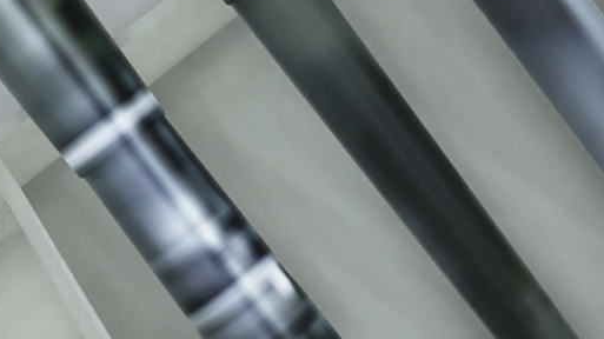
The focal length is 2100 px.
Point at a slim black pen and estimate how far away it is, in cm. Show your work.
Pixel: (418, 165)
Opposite edges: (282, 70), (348, 21)
Apparent span = sqrt((348 - 282)^2 + (70 - 21)^2) = 82 px
Real span ≈ 1.2 cm
Depth = focal length * real span / apparent span = 2100 * 1.2 / 82 = 30.7 cm
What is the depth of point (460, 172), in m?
0.338
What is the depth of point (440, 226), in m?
0.313
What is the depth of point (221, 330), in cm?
30.7
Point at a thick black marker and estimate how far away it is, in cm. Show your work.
Pixel: (68, 67)
Opposite edges: (78, 176), (164, 112)
Apparent span = sqrt((164 - 78)^2 + (176 - 112)^2) = 107 px
Real span ≈ 1.6 cm
Depth = focal length * real span / apparent span = 2100 * 1.6 / 107 = 31.4 cm
